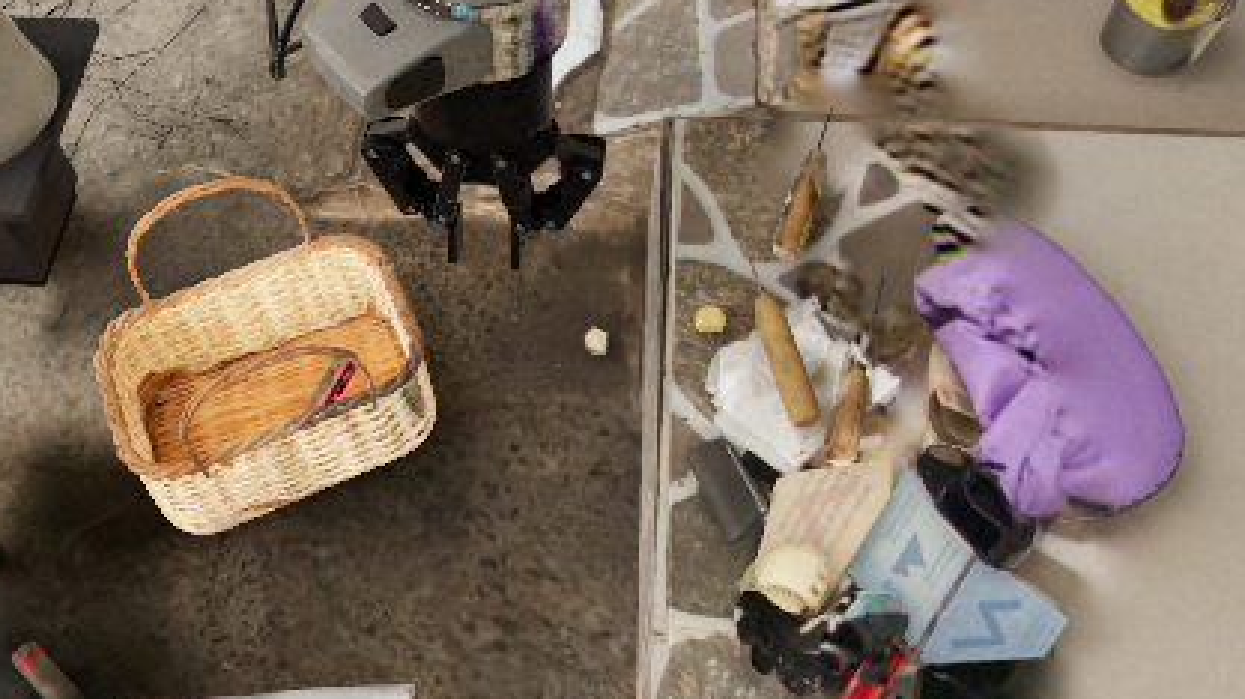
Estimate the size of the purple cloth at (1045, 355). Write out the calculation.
Physical size ≈ 21.5 cm
Edge pixels: (979, 206), (1116, 513)
Size in the image = √((1116 − 979)² + (513 − 206)²) = 336 px
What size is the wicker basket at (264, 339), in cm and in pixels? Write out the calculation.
Physical size ≈ 25.6 cm
Edge pixels: (186, 188), (311, 492)
Size in the image = √((311 − 186)² + (492 − 188)²) = 329 px
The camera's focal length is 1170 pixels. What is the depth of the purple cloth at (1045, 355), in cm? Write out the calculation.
Depth = focal length × physical size / size in the image = 1170 × 21.5 / 336 = 74.9 cm
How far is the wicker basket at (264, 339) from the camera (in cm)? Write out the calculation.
Depth = focal length × physical size / size in the image = 1170 × 25.6 / 329 = 91.0 cm
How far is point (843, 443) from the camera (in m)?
0.73
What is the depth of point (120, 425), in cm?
83.8
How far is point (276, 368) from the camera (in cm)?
98.5
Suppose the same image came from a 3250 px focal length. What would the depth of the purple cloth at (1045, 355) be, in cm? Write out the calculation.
Depth = focal length × physical size / size in the image = 3250 × 21.5 / 336 = 208.0 cm
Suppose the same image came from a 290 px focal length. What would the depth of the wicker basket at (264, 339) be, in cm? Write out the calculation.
Depth = focal length × physical size / size in the image = 290 × 25.6 / 329 = 22.6 cm
